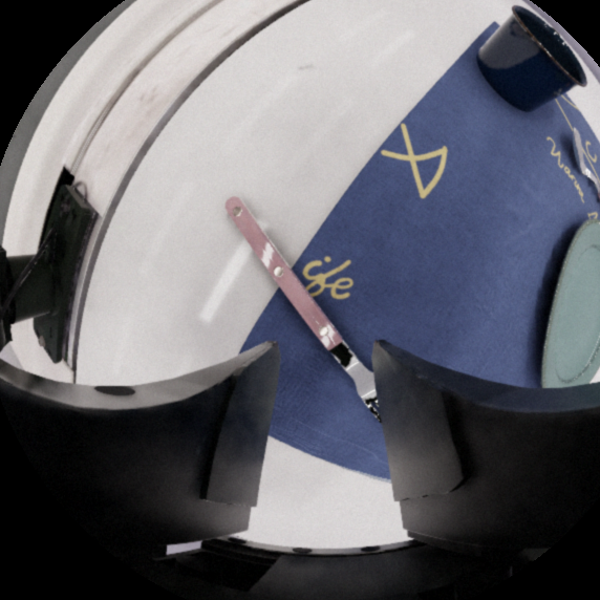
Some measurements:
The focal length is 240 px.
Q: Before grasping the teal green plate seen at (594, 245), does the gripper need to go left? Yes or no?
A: no
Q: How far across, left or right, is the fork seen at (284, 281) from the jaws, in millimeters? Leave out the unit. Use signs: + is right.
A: -25
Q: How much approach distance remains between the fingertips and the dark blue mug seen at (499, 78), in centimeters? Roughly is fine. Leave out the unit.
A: 15
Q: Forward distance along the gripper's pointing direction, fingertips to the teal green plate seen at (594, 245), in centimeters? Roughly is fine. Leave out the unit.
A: 7
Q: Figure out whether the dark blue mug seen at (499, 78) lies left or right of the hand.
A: right
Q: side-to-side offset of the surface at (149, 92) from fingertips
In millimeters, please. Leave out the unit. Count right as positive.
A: -165
